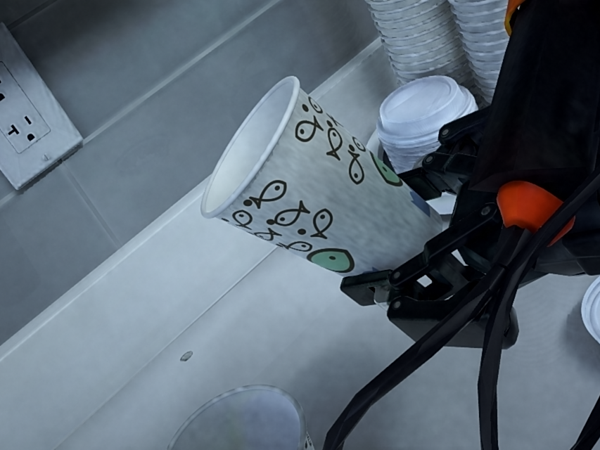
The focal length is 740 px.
What's the distance between the spot at (484, 177) and the spot at (403, 67) (inches)? Leave out the unit. Answer: 19.8
What's the distance between the cup lid at (406, 105) and the spot at (520, 148) (inches)? Leave out the unit. Answer: 18.0
What's the distance between the spot at (56, 16) and the spot at (240, 328) (inches)? Leave out the unit. Answer: 12.2
What's the distance between the spot at (388, 172) and the spot at (575, 16) (inches)? Leave out the unit. Answer: 5.9
Tell me the distance from the camera to the spot at (403, 67). Use inches. Leave out the unit. Answer: 28.2
which is nearer, the spot at (240, 328) or the spot at (520, 148) Answer: spot at (520, 148)
Say the depth of the cup lid at (406, 105). Use inches. Leave out the unit. Answer: 26.6
